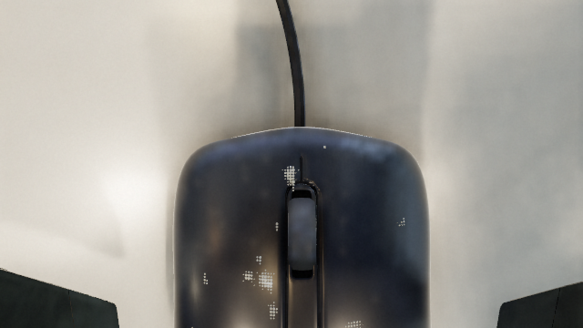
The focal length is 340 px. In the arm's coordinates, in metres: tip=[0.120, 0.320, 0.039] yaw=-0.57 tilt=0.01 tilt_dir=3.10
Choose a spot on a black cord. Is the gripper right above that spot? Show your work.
Black cord: pixel (285, 5)
Spot straight below the gripper: (306, 270)
Error right in the image: about -0.006 m
Error up in the image: about 0.064 m
Image right, in the arm's axes = (cos(yaw), sin(yaw)) = (cos(-0.57), sin(-0.57)) = (0.842, -0.540)
Image up, in the arm's axes = (-sin(yaw), cos(yaw)) = (0.540, 0.842)
Move = error right * image right + error up * image up = -0.006 * (0.842, -0.540) + 0.064 * (0.540, 0.842) = (0.030, 0.057) m
Target = tip + move = (0.120, 0.320) + (0.030, 0.057) = (0.150, 0.377) m
Length of the move = sqrt(0.030^2 + 0.057^2) = 0.064 m
Lined up (within 0.02 m)? 0.064 >= 0.02, so no
